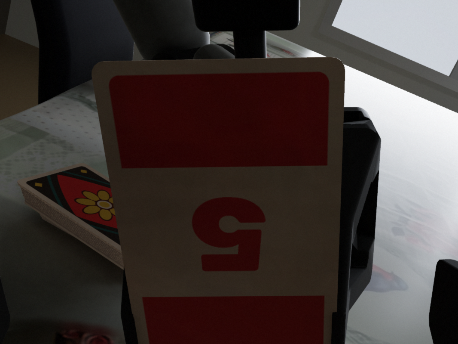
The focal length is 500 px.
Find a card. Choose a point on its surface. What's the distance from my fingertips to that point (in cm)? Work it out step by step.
Where the fingertips would meet: at (218, 289), depth ≈ 9.1 cm
Card: at (267, 163), depth ≈ 11.4 cm
Ahead = object depth − fingertip depth = 11.4 − 9.1 = 2.3 cm
Right of the fingertips ≈ 0.9 cm
Down from the fingertips ≈ -2.3 cm
Distance = √(ahead² + right² + down²) = √(2.3² + 0.9² + (-2.3)²) = 3.4 cm
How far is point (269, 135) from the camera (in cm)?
11.1
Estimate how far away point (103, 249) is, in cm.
28.0
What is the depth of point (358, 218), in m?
0.162
